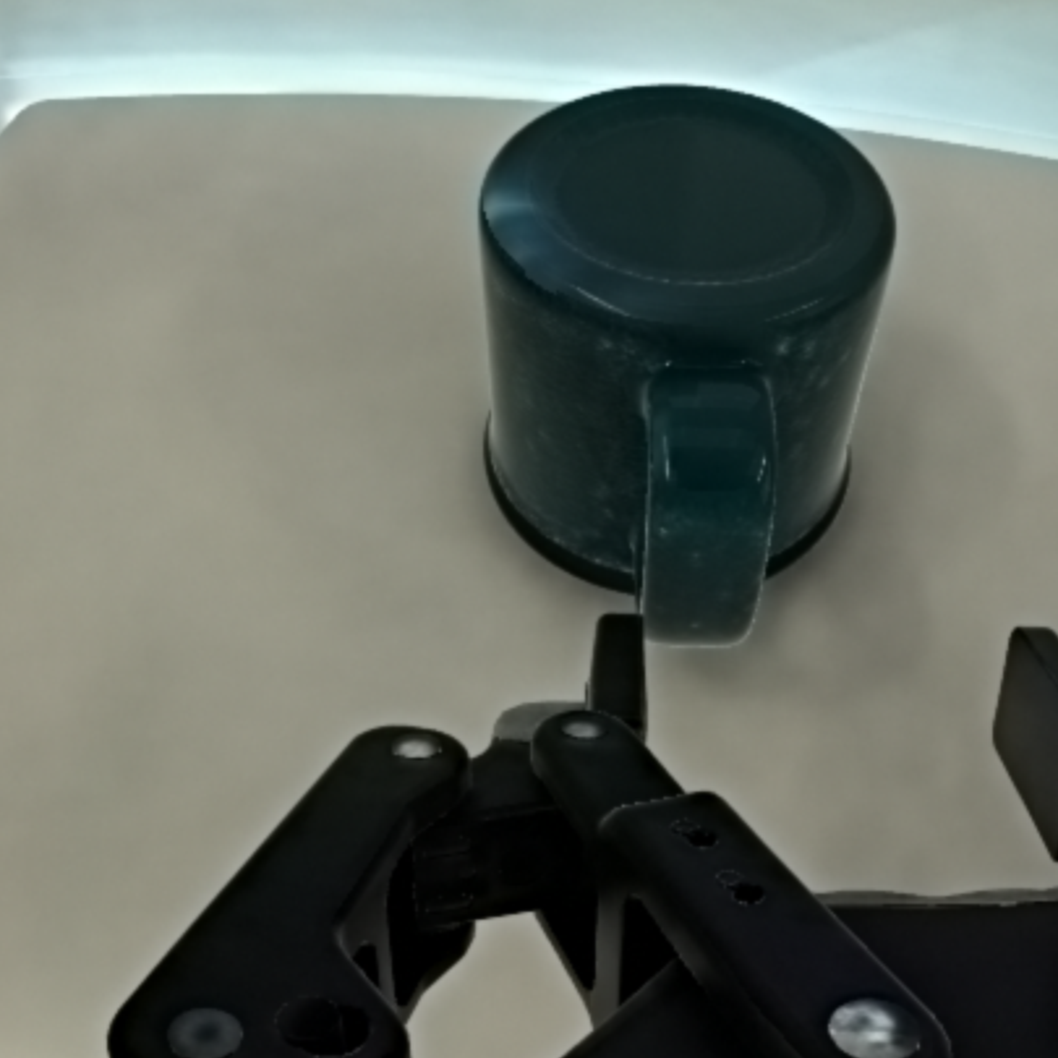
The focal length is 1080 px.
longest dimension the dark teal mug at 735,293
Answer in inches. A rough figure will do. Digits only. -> 5
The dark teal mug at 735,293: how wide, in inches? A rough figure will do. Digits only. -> 3
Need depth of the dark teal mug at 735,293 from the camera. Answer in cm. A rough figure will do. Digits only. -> 21
